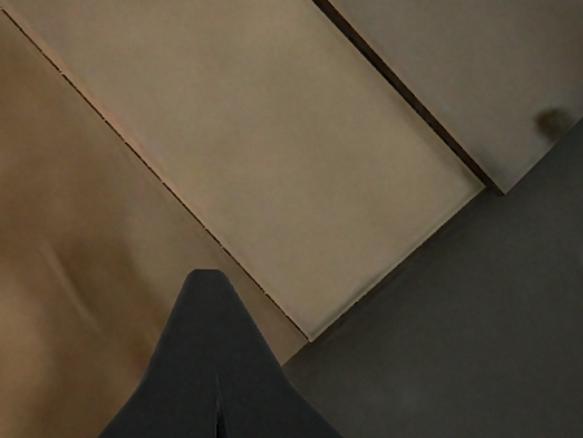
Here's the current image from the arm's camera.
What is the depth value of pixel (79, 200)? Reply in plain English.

About 20.9 centimeters.

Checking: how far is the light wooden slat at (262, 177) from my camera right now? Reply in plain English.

About 21.4 centimeters from the camera.

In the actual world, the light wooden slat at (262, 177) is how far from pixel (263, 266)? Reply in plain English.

Straight line: 2.0 centimeters.

